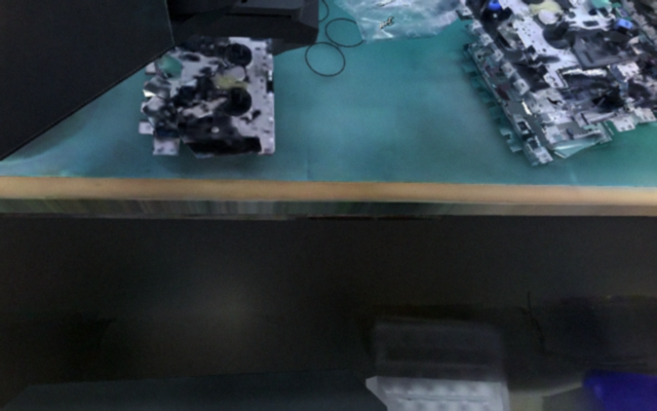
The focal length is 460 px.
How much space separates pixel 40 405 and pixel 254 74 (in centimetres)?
63.4

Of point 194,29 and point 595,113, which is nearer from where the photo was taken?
point 194,29

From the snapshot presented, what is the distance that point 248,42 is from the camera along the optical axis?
348 millimetres

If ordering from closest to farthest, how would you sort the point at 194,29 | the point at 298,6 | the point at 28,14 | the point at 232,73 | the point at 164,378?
the point at 28,14, the point at 194,29, the point at 298,6, the point at 232,73, the point at 164,378

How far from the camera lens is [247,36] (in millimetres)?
259

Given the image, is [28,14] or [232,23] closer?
[28,14]

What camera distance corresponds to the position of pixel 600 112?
0.360m

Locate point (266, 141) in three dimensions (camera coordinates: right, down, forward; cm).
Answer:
(-4.3, -4.4, 31.7)

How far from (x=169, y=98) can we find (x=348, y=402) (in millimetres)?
591

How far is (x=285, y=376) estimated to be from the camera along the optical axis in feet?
2.427

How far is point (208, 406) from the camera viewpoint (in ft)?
2.319

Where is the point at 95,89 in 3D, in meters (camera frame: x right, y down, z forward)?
(-0.059, -0.029, 0.117)

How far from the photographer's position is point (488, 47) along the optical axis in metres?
0.351

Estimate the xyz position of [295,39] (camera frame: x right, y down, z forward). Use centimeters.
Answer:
(-1.9, -9.5, 26.5)

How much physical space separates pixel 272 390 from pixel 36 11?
71.8cm

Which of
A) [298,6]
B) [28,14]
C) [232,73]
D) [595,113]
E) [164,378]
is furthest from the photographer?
[164,378]

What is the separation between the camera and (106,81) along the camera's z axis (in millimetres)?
118

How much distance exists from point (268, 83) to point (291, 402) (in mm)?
557

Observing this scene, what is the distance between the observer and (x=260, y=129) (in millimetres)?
320

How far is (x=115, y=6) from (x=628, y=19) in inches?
19.36

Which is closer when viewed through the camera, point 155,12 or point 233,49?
point 155,12

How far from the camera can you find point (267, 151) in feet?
1.030

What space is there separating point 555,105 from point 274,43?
222 millimetres
